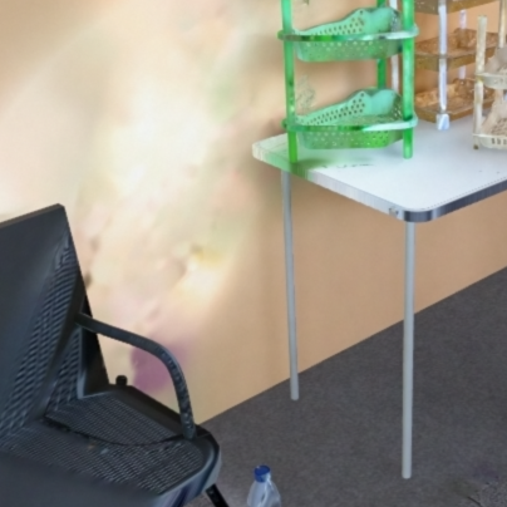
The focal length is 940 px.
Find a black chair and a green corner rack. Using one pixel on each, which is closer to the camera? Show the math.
Black chair: pixel (0, 330), depth ~ 180.8 cm
Green corner rack: pixel (379, 28), depth ~ 235.9 cm
Depths: 180.8 < 235.9
Closer: black chair
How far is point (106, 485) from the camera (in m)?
1.684
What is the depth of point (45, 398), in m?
1.879
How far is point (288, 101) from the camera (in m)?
2.155
